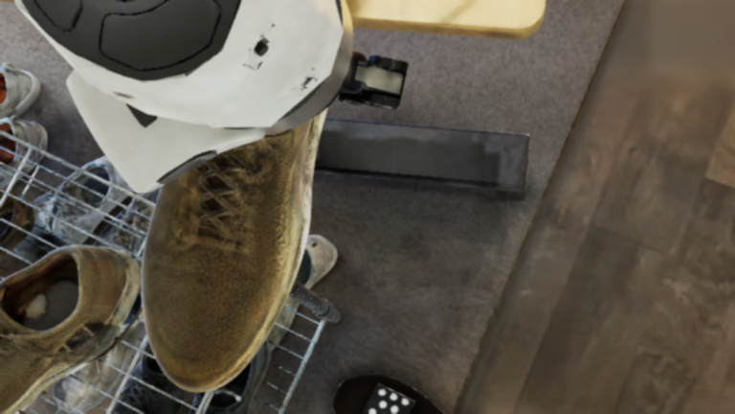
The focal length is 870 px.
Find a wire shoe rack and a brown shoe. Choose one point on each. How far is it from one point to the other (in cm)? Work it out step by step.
Wire shoe rack: pixel (32, 147), depth ≈ 105.6 cm
Brown shoe: pixel (48, 308), depth ≈ 97.0 cm
Difference across the image ≈ 19.1 cm
Depth difference = 105.6 - 97.0 = 8.6 cm
Distance = √(difference across the image² + depth difference²) = √(19.1² + 8.6²) = 20.9 cm
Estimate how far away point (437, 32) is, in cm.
74.6
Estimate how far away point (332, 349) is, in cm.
153.8
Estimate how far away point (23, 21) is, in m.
1.753
